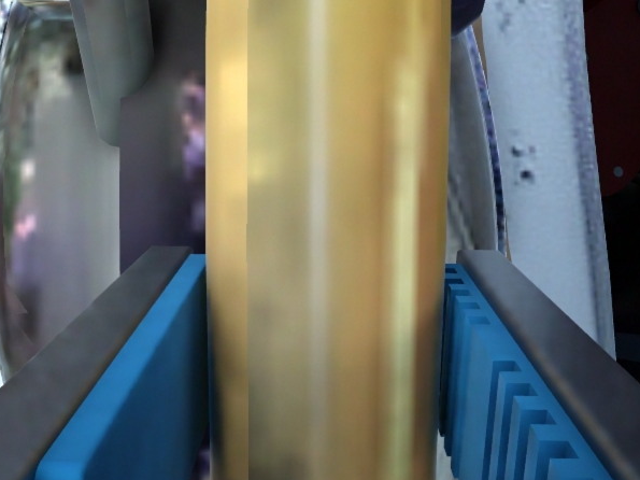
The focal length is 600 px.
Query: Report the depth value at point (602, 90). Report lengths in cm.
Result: Roughly 71.4 centimeters.
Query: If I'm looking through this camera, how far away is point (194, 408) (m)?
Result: Roughly 0.071 meters.
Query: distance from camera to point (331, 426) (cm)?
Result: Roughly 6.2 centimeters.
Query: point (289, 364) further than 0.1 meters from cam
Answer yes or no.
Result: No.
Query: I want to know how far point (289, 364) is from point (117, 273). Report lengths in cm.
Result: Roughly 7.9 centimeters.
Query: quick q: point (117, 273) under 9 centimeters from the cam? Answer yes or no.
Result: No.
